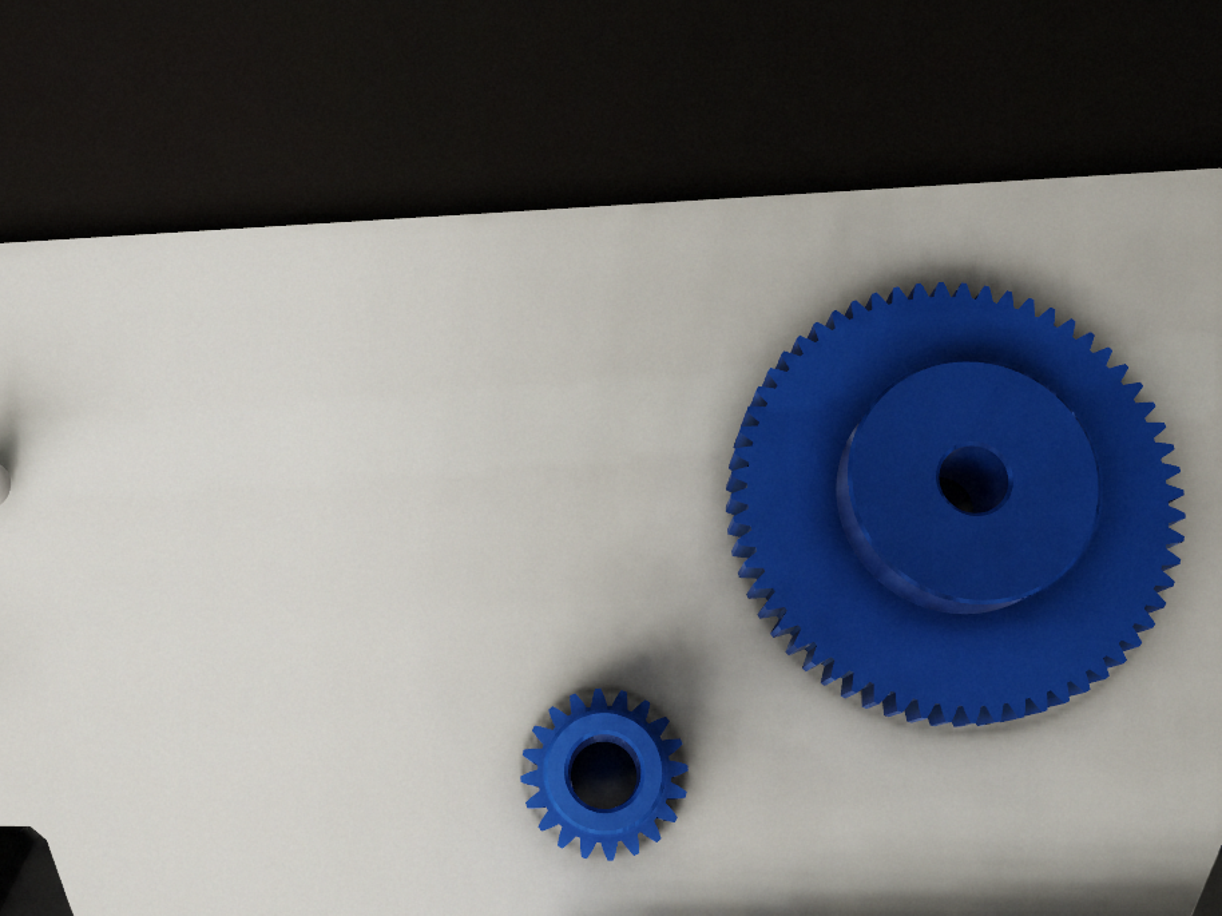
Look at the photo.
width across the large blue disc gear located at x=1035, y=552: 62 millimetres
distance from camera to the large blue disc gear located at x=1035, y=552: 200 millimetres
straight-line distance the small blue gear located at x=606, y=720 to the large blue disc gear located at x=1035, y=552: 60 millimetres
